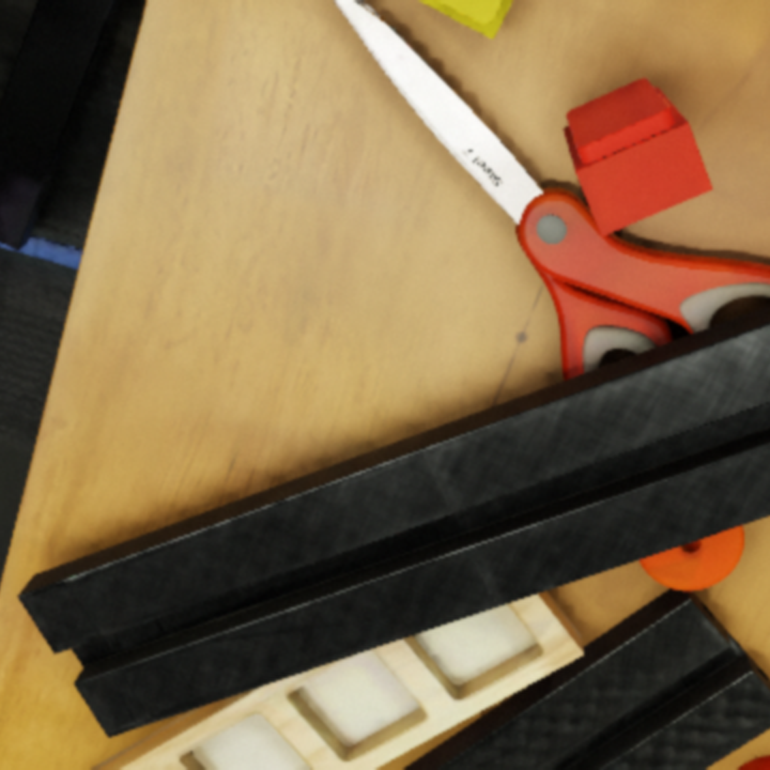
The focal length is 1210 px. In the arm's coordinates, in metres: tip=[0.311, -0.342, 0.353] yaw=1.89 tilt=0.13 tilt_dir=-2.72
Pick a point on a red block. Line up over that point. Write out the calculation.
Red block: at (653, 142)
Going straight down, the gripper lands at: (521, 77)
Error right in the picture ~ 0.033 m
Error up in the picture ~ -0.008 m
Picture right, in the arm's axes = (cos(yaw), sin(yaw)) = (cos(1.89), sin(1.89)) = (-0.314, 0.949)
Picture up, in the arm's axes = (-sin(yaw), cos(yaw)) = (-0.949, -0.314)
Move = error right * picture right + error up * picture up = 0.033 * (-0.314, 0.949) + (-0.008) * (-0.949, -0.314) = (-0.003, 0.034) m
New position = tip + move = (0.311, -0.342) + (-0.003, 0.034) = (0.308, -0.308) m
Distance to move = sqrt((-0.003)**2 + 0.034**2) = 0.034 m
Lined up before the move (within 0.02 m)? 0.034 >= 0.02, so no
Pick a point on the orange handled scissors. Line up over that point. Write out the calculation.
Orange handled scissors: at (638, 283)
Going straight down, the gripper lands at: (521, 77)
Error right in the picture ~ 0.037 m
Error up in the picture ~ -0.062 m
Picture right, in the arm's axes = (cos(yaw), sin(yaw)) = (cos(1.89), sin(1.89)) = (-0.314, 0.949)
Picture up, in the arm's axes = (-sin(yaw), cos(yaw)) = (-0.949, -0.314)
Move = error right * picture right + error up * picture up = 0.037 * (-0.314, 0.949) + (-0.062) * (-0.949, -0.314) = (0.047, 0.055) m
New position = tip + move = (0.311, -0.342) + (0.047, 0.055) = (0.358, -0.287) m
Distance to move = sqrt(0.047**2 + 0.055**2) = 0.072 m
Lined up before the move (within 0.02 m)? 0.072 >= 0.02, so no
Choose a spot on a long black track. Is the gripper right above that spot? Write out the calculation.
Long black track: at (574, 488)
Going straight down, the gripper lands at: (521, 77)
Error right in the picture ~ 0.019 m
Error up in the picture ~ -0.131 m
Picture right, in the arm's axes = (cos(yaw), sin(yaw)) = (cos(1.89), sin(1.89)) = (-0.314, 0.949)
Picture up, in the arm's axes = (-sin(yaw), cos(yaw)) = (-0.949, -0.314)
Move = error right * picture right + error up * picture up = 0.019 * (-0.314, 0.949) + (-0.131) * (-0.949, -0.314) = (0.118, 0.059) m
New position = tip + move = (0.311, -0.342) + (0.118, 0.059) = (0.429, -0.283) m
Distance to move = sqrt(0.118**2 + 0.059**2) = 0.132 m
Lined up (within 0.02 m)? 0.132 >= 0.02, so no
